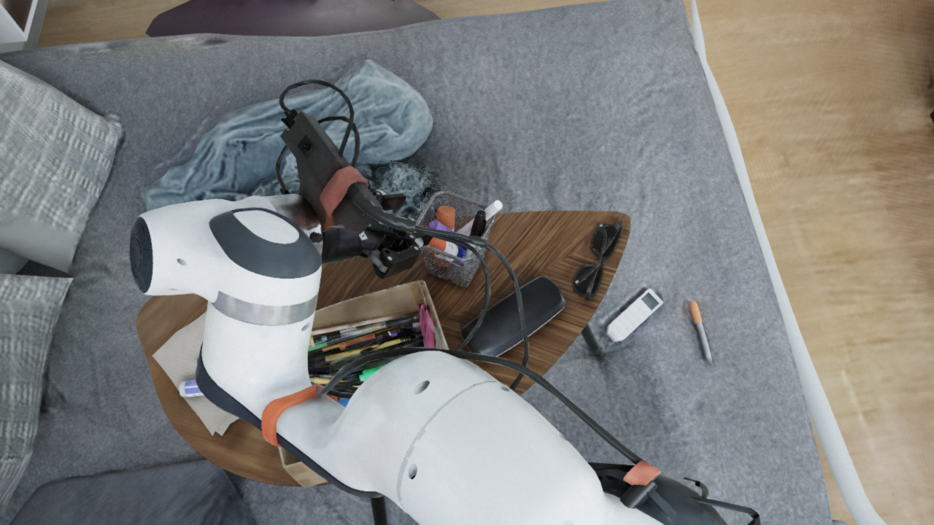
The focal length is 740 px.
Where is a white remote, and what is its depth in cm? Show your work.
Location: (638, 307)
Edge pixels: (610, 337), (656, 295)
Size in pixels = √((656 - 610)² + (337 - 295)²) = 62 px
Physical size ≈ 13.9 cm
Distance from the camera = focal length · physical size / size in pixels = 740 · 13.9 / 62 = 165.9 cm
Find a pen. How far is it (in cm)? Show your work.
Location: (398, 321)
Edge pixels: (316, 339), (418, 316)
Size in pixels = √((418 - 316)² + (339 - 316)²) = 105 px
Physical size ≈ 14.5 cm
Distance from the camera = focal length · physical size / size in pixels = 740 · 14.5 / 105 = 102.2 cm
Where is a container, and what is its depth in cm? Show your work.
Location: (452, 277)
Edge pixels: (423, 262), (476, 271)
Size in pixels = √((476 - 423)² + (271 - 262)²) = 54 px
Physical size ≈ 8.2 cm
Distance from the camera = focal length · physical size / size in pixels = 740 · 8.2 / 54 = 112.4 cm
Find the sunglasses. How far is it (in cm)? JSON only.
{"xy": [591, 273], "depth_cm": 108.4}
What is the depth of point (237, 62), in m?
1.975
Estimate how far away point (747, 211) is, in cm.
170.3
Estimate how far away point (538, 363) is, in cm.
105.0
